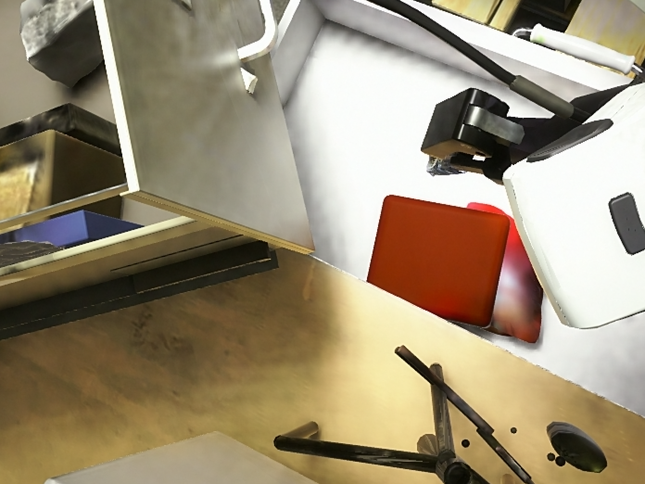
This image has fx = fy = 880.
1. Tell me the distance from the viewpoint to point (356,169). (in cm) Format: JSON
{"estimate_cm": 94}
2. Of point (241,334) and the black tripod stand at (444,461), which is a longer way from the camera? Format: JSON
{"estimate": "point (241,334)"}
3. Does point (69,56) sit beyond the 35 centimeters mark from the camera? Format: JSON
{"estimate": true}
4. Distance from point (69,56) to the black tripod stand at (444,461) (cm)? Format: JSON
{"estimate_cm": 41}
